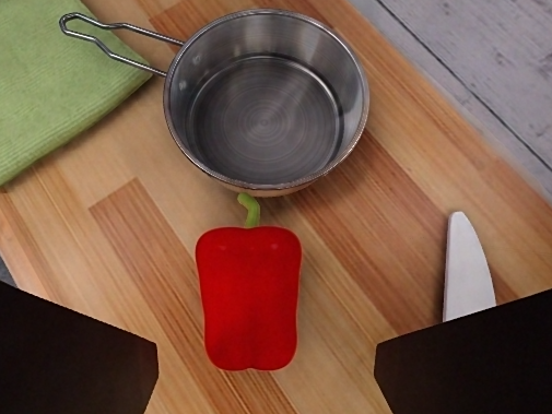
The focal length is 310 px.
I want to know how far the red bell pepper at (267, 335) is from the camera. About 11.2 cm
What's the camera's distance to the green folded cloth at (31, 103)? About 16.1 cm
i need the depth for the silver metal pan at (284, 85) About 18.6 cm
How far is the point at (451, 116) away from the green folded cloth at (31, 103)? About 23.3 cm
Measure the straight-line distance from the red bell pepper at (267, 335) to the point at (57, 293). About 11.2 cm
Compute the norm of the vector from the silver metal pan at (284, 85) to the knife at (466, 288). About 14.3 cm
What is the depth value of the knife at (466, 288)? About 15.6 cm
